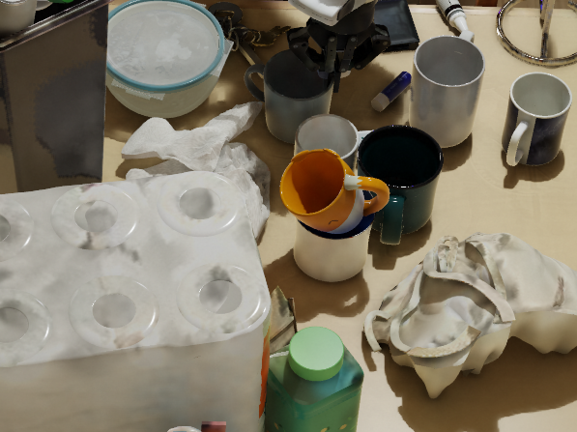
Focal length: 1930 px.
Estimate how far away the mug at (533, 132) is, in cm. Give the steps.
True size ~ 11.9 cm
Edge pixels: (528, 165), (545, 72)
Size in pixels = sqrt((545 - 528)**2 + (165 - 72)**2) = 95 px
Distance from the camera = focal length * true size / size in pixels = 1930 * 11.9 / 95 = 241.8 cm
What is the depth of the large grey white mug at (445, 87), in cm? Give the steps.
True size ~ 8.8 cm
Edge pixels: (411, 84), (481, 91)
Size in pixels = sqrt((481 - 411)**2 + (91 - 84)**2) = 70 px
Distance from the camera = focal length * true size / size in pixels = 1930 * 8.8 / 70 = 242.6 cm
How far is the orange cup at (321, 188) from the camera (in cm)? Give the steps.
True size ~ 11.2 cm
Edge pixels: (287, 167), (366, 216)
Size in pixels = sqrt((366 - 287)**2 + (216 - 167)**2) = 93 px
Distance from the camera = focal length * true size / size in pixels = 1930 * 11.2 / 93 = 232.4 cm
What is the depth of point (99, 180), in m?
2.32
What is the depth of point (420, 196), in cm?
231.1
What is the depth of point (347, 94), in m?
2.50
